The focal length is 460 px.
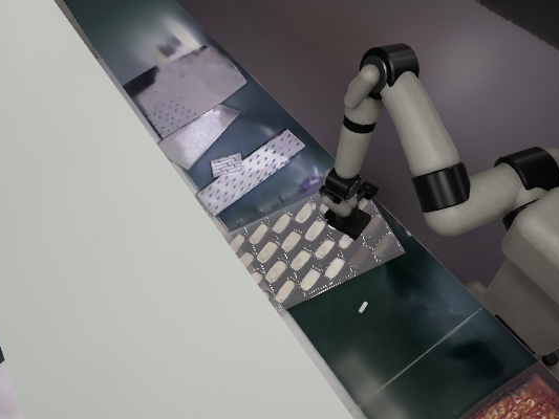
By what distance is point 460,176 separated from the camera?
0.735 metres

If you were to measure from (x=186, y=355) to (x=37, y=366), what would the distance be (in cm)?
24.4

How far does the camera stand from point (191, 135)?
1.554 m

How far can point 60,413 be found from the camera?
2.231 feet

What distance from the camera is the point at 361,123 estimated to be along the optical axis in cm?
87.5

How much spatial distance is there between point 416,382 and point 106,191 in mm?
804

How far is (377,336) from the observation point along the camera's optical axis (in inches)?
44.65

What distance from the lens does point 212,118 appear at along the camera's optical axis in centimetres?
157.5

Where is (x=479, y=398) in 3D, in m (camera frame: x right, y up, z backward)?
(0.447, -0.422, -1.032)

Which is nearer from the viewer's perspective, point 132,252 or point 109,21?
point 132,252

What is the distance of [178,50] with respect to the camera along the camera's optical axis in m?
1.784

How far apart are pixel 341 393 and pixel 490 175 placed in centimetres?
62.2

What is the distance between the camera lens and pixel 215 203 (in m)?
1.402

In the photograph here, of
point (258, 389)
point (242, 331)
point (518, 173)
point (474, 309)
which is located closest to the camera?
point (258, 389)

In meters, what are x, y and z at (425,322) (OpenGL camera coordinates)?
(0.357, -0.276, -1.132)

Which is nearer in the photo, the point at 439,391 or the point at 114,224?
the point at 114,224

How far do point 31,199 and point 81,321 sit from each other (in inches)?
11.58
